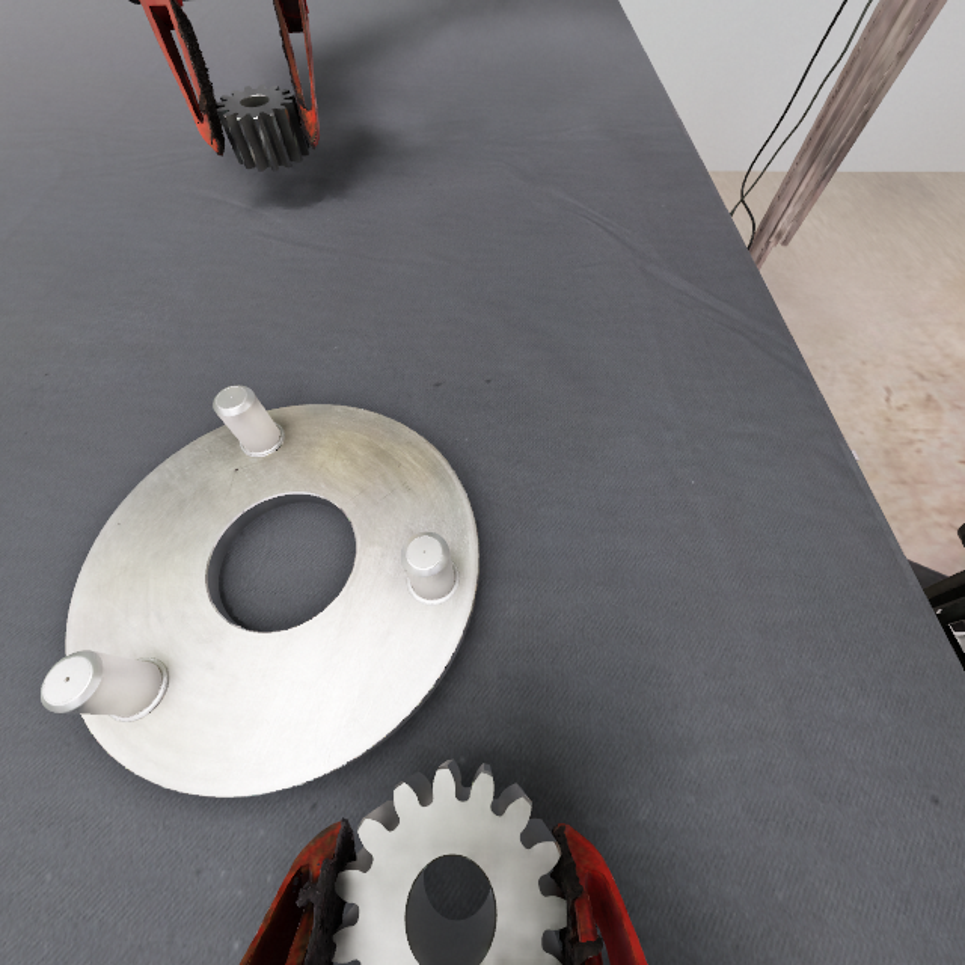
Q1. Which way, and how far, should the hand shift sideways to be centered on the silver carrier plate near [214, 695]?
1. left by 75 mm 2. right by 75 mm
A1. 1

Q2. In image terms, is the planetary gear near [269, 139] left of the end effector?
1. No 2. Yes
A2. 2

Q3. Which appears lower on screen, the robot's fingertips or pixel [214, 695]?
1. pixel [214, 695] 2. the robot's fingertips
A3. 2

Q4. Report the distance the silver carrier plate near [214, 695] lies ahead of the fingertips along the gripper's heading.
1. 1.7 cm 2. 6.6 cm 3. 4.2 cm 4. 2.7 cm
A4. 3

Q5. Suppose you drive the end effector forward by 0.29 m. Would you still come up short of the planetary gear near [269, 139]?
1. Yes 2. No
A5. 2

